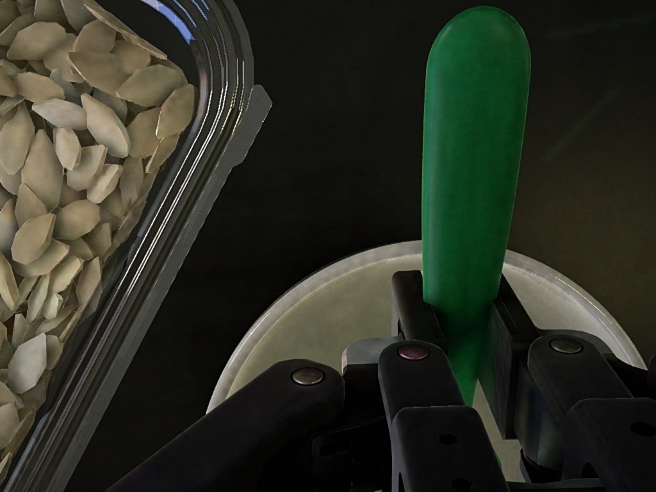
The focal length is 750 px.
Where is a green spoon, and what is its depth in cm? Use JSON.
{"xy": [480, 70], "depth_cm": 12.1}
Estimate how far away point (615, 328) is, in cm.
18.1
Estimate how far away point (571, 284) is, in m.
0.180
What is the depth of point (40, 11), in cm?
19.8
